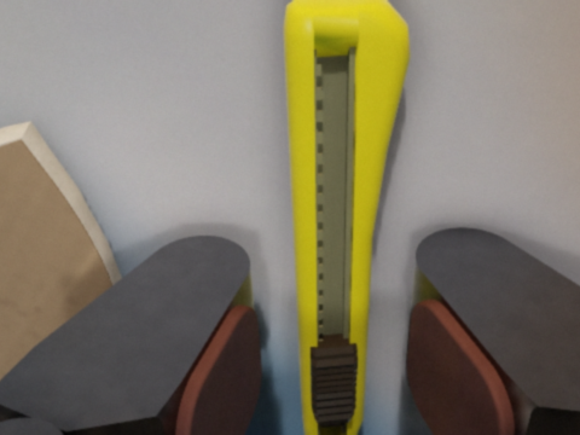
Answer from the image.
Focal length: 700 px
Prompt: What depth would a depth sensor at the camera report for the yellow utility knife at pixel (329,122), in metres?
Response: 0.13

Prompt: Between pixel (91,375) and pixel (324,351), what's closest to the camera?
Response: pixel (91,375)

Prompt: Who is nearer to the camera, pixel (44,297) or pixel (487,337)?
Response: pixel (487,337)

